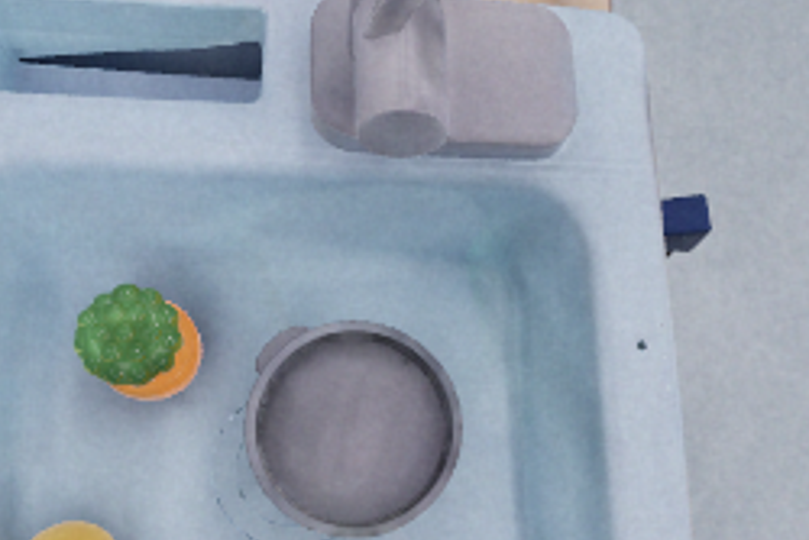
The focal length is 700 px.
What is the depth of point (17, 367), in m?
0.244
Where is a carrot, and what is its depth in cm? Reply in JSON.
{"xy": [131, 328], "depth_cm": 22.2}
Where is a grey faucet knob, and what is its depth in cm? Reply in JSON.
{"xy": [412, 105], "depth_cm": 17.7}
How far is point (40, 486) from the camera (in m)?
0.247
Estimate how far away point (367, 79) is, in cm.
18.2
